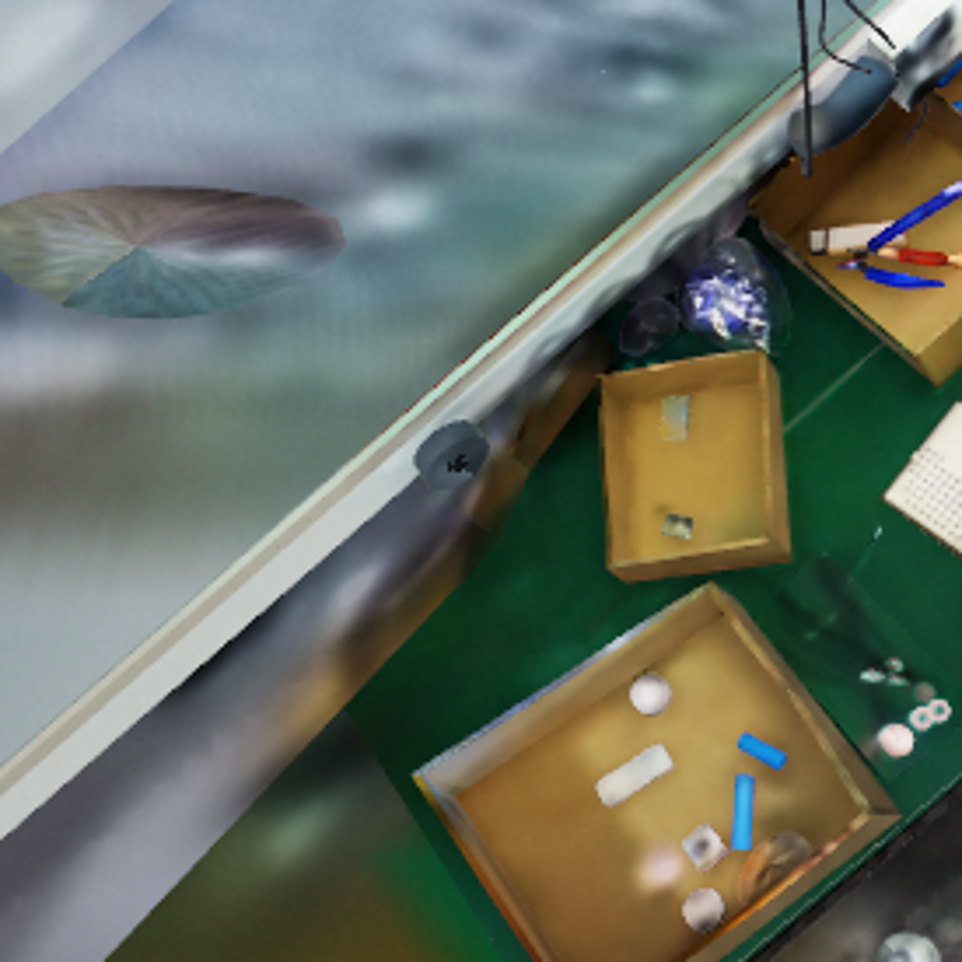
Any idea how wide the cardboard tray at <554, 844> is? 32 cm
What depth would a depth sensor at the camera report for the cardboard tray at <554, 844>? 143 cm
